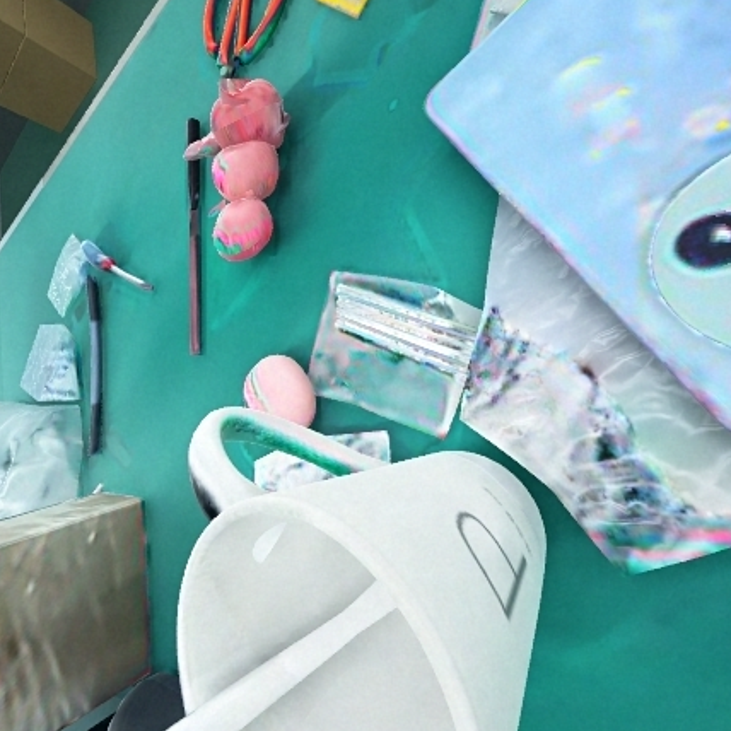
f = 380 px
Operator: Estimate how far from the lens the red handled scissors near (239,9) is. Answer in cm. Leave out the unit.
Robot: 24.9
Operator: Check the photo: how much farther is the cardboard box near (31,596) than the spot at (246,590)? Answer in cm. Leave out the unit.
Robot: 12.7
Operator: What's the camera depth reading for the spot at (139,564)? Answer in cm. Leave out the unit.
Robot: 29.3
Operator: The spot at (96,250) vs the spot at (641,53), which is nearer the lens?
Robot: spot at (641,53)
